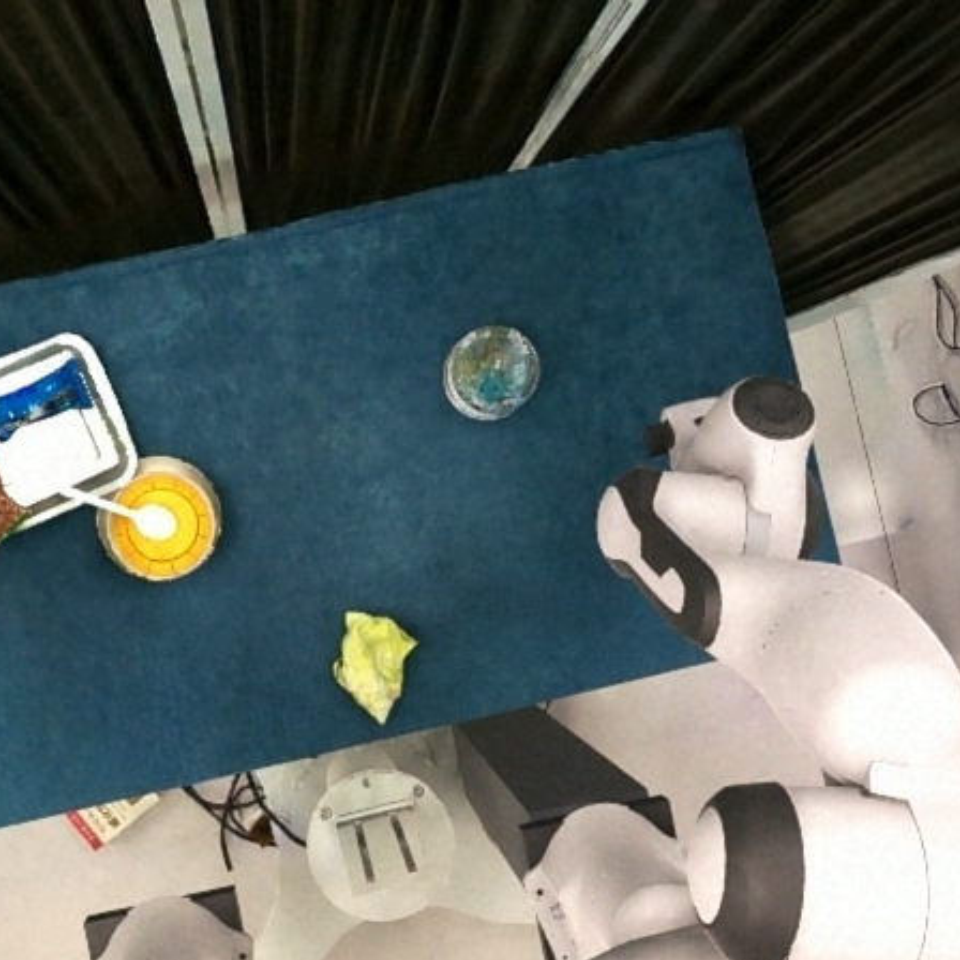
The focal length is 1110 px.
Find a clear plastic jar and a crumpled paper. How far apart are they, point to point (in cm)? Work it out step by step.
Clear plastic jar: pixel (504, 363), depth ≈ 121.1 cm
Crumpled paper: pixel (373, 673), depth ≈ 123.2 cm
Difference across the image ≈ 36.9 cm
Depth difference = 123.2 − 121.1 = 2.1 cm
Distance = √(difference across the image² + depth difference²) = √(36.9² + 2.1²) = 37.0 cm
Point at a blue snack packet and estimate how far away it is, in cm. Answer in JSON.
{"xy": [73, 391], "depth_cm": 123.9}
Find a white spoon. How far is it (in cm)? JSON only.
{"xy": [157, 521], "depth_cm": 121.7}
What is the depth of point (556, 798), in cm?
131.4
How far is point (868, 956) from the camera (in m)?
0.608
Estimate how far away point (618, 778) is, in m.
1.340
